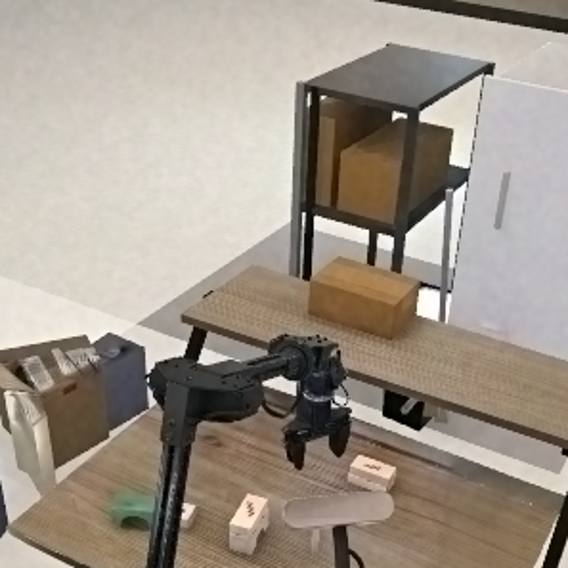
the cardboard box at pixel (331, 299) depth from viewpoint: 4.4 feet.
the point at (513, 557) depth from viewpoint: 3.6 feet.
depth reading for the point at (356, 203): 7.5 feet.
camera depth of the point at (473, 352): 4.3 feet.
d(the point at (209, 563), the cardboard box at pixel (331, 299)): 1.5 feet.
the point at (360, 119) depth from viewpoint: 7.8 feet.
camera range to the point at (209, 563): 3.6 feet.
estimated 3D distance, the point at (356, 203) to the point at (513, 557): 4.4 feet.
